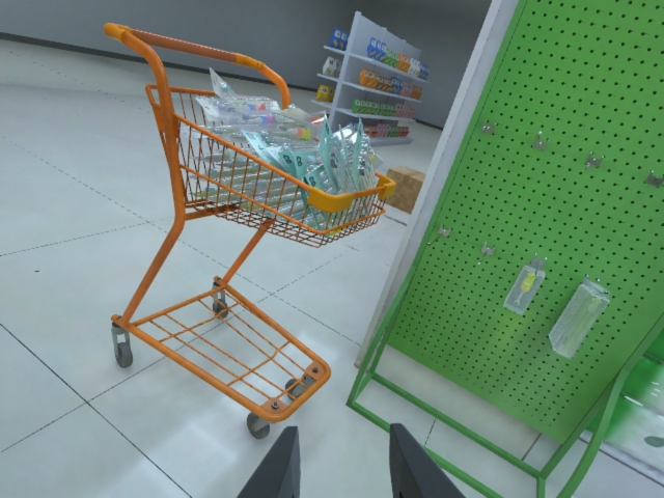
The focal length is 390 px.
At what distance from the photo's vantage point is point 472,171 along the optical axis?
3.438ft

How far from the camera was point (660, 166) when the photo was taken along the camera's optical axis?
85.7cm

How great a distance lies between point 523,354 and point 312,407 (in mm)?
642

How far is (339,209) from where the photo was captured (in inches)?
28.21

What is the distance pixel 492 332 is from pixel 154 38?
1164mm

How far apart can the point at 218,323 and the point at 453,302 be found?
2.752ft

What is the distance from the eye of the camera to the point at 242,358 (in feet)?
4.290

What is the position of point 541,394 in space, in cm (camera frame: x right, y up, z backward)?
(59.8, -41.7, -110.9)

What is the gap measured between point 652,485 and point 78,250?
2094mm

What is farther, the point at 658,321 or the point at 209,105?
the point at 658,321

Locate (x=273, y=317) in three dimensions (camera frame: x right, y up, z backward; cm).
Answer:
(-23.4, -27.6, -154.9)

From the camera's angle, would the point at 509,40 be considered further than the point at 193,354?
No

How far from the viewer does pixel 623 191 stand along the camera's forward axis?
90.0cm

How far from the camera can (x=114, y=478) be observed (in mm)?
874

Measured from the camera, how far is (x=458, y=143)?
107.1 cm

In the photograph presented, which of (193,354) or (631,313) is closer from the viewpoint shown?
(631,313)

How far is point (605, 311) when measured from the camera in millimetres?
979
